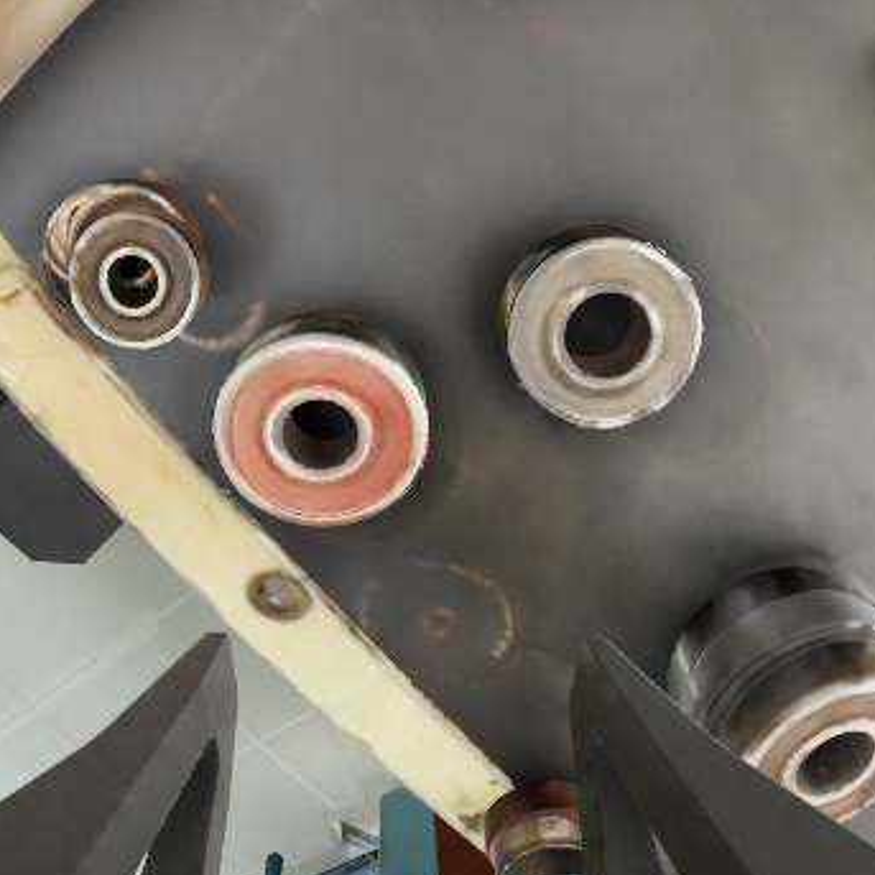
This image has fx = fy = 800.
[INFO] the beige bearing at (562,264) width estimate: 3.6 cm
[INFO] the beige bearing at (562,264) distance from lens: 12.5 cm
